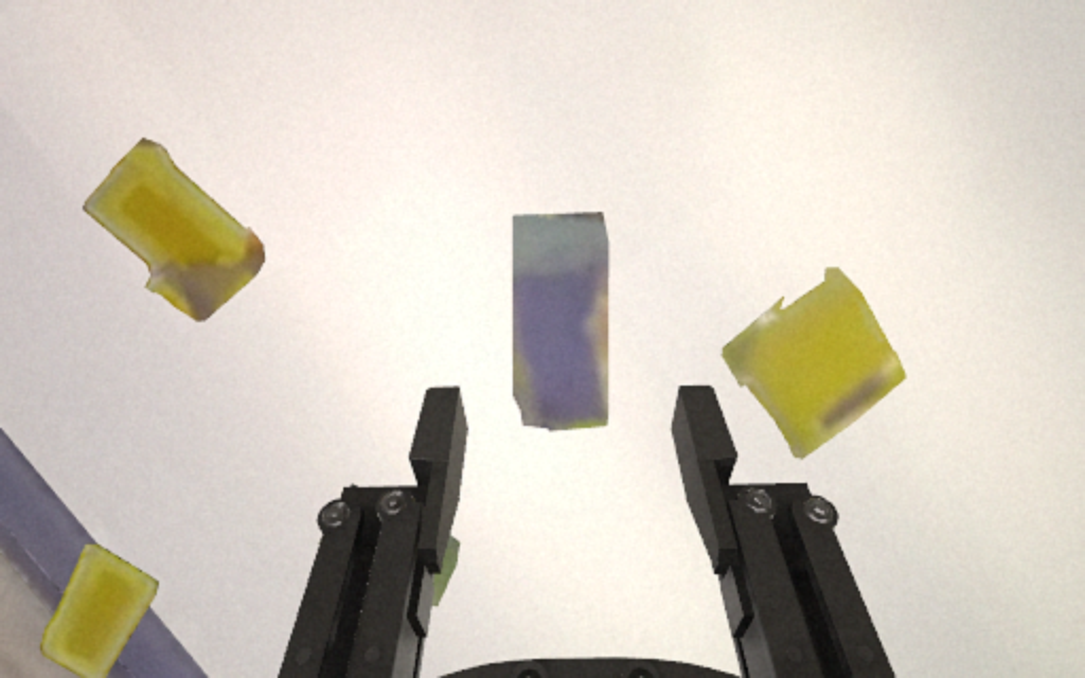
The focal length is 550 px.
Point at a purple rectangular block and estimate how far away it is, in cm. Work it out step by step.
Pixel: (577, 270)
Edge pixels: (560, 214), (560, 430)
Apparent span = 430 - 214 = 216 px
Real span ≈ 5.6 cm
Depth = focal length × real span / apparent span = 550 × 5.6 / 216 = 14.3 cm
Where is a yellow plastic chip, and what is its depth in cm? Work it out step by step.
Pixel: (806, 390)
Edge pixels: (760, 404), (874, 316)
Apparent span = √((874 - 760)² + (404 - 316)²) = 144 px
Real span ≈ 3.7 cm
Depth = focal length × real span / apparent span = 550 × 3.7 / 144 = 14.1 cm
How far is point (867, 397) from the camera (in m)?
0.14
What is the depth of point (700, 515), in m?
0.10
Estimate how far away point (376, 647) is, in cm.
8.1
